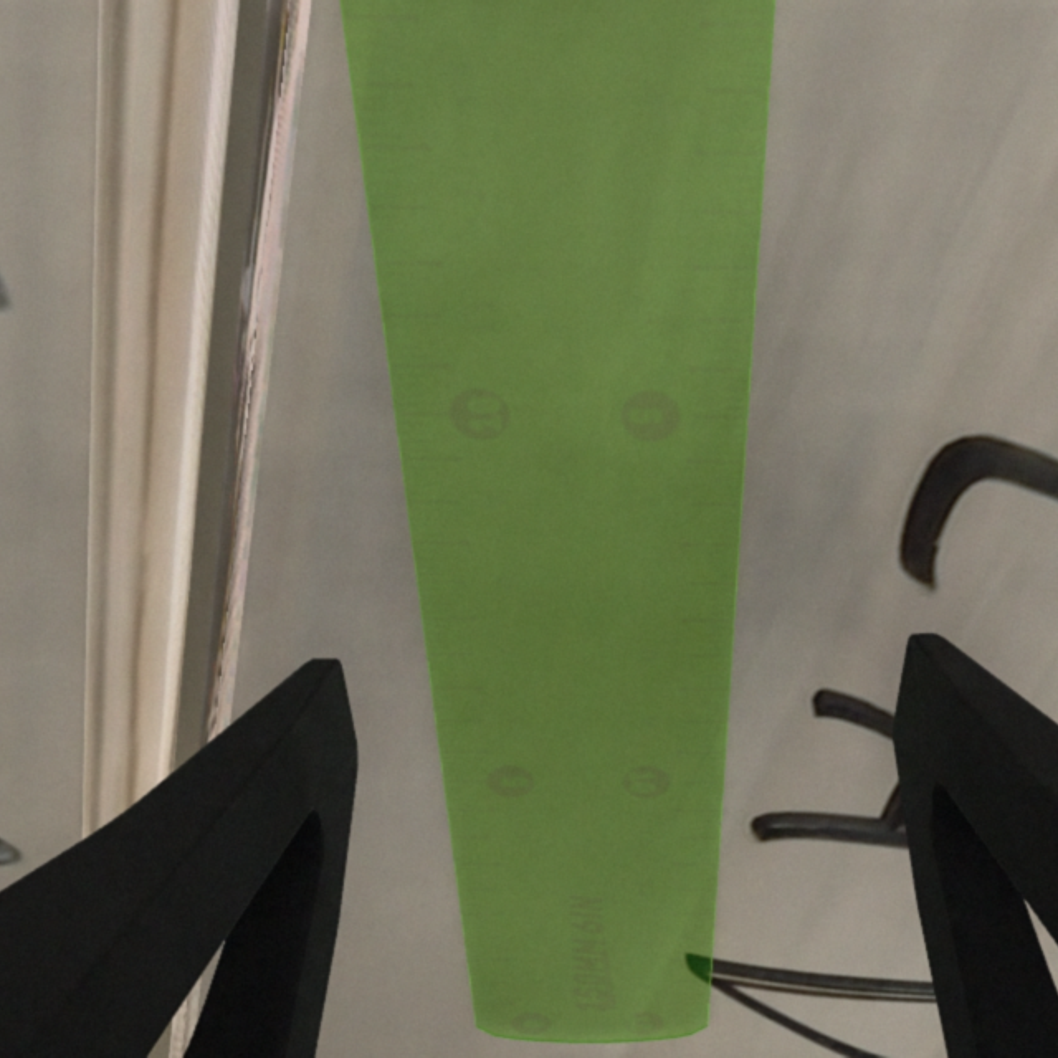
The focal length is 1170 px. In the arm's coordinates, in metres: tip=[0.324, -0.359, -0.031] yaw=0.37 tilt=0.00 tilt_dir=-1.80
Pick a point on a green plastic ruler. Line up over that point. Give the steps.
Green plastic ruler: at (587, 544)
Going straight down, the gripper lands at: (624, 629)
Offset right in the picture: about -0.003 m
Offset up in the picture: about 0.011 m
Picture right, in the arm's axes = (cos(yaw), sin(yaw)) = (cos(0.37), sin(0.37)) = (0.932, 0.362)
Picture up, in the arm's axes = (-sin(yaw), cos(yaw)) = (-0.362, 0.932)
Move = offset right * picture right + offset up * picture up = -0.003 * (0.932, 0.362) + 0.011 * (-0.362, 0.932) = (-0.007, 0.009) m
Target = tip + move = (0.324, -0.359) + (-0.007, 0.009) = (0.317, -0.350) m
Length of the move = sqrt((-0.007)^2 + 0.009^2) = 0.011 m
Lined up before moving (within 0.02 m)? 0.011 < 0.02, so yes
